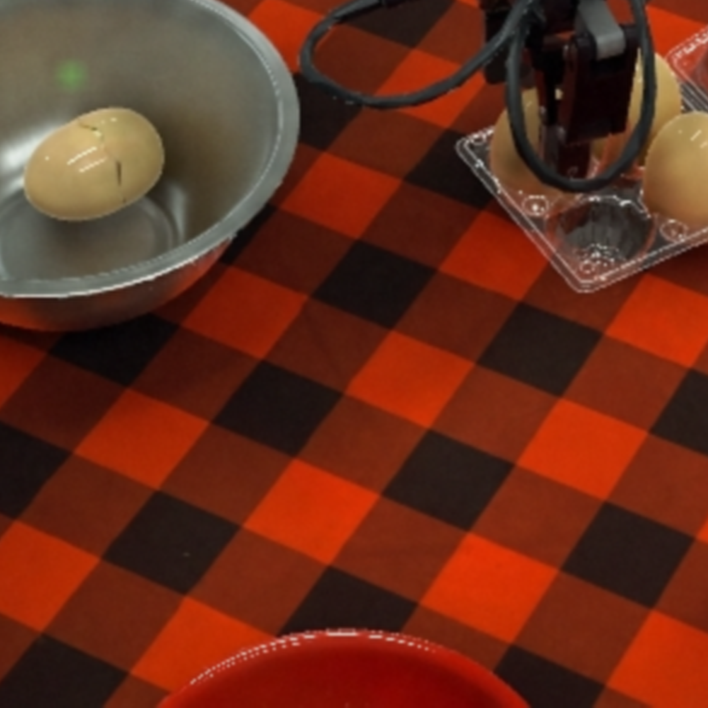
- the beige oval food at [88, 189] width (real): 3.9cm.
- camera depth of the beige oval food at [88, 189]: 116.2cm.
